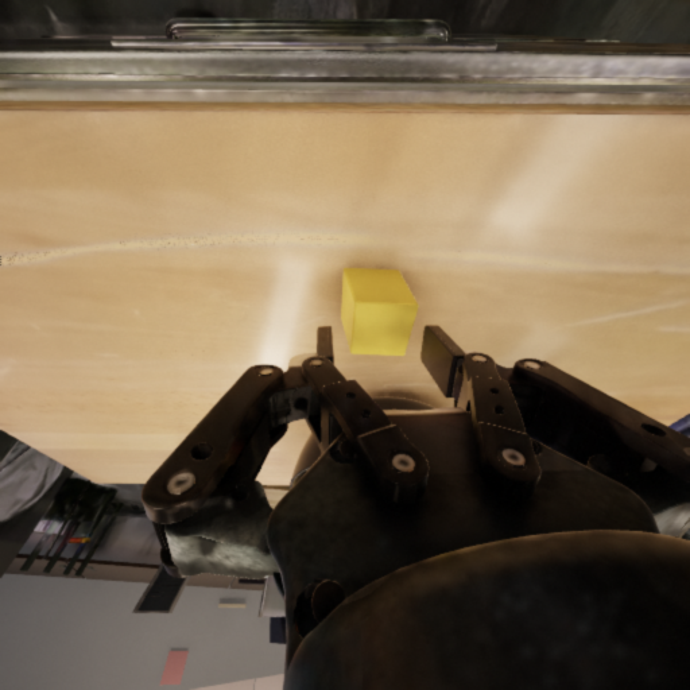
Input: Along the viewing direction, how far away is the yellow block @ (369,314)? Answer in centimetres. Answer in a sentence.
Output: The depth is 15.5 cm.
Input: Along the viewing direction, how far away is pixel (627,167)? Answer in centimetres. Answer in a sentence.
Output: The depth is 13.4 cm.
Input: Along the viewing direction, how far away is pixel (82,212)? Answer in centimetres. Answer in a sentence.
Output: The depth is 15.1 cm.
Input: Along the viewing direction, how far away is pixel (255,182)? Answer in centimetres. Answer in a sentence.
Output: The depth is 14.0 cm.
